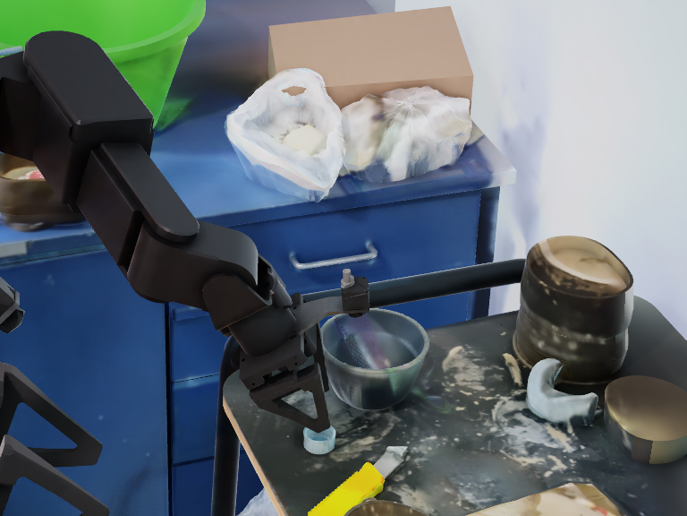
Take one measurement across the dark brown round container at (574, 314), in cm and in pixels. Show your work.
Actual size ≈ 15.5 cm
Opposite edges: (567, 377), (583, 237)
Apparent size = √((583 − 567)² + (377 − 237)²) = 141 px
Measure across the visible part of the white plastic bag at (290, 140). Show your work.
Actual size ≈ 14.2 cm
Opposite edges: (243, 167), (341, 113)
Apparent size = √((341 − 243)² + (167 − 113)²) = 112 px
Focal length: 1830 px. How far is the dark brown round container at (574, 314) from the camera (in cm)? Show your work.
Distance from the camera = focal length × actual size / apparent size = 1830 × 15.5 / 141 = 201.2 cm
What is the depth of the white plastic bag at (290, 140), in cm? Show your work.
Distance from the camera = focal length × actual size / apparent size = 1830 × 14.2 / 112 = 232.0 cm
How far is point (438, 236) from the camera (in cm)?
230.2
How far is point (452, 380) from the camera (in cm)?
188.0
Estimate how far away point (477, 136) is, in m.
2.346
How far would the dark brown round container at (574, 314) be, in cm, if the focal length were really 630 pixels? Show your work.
Distance from the camera = focal length × actual size / apparent size = 630 × 15.5 / 141 = 69.3 cm
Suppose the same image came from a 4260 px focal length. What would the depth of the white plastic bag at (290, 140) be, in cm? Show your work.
Distance from the camera = focal length × actual size / apparent size = 4260 × 14.2 / 112 = 540.1 cm
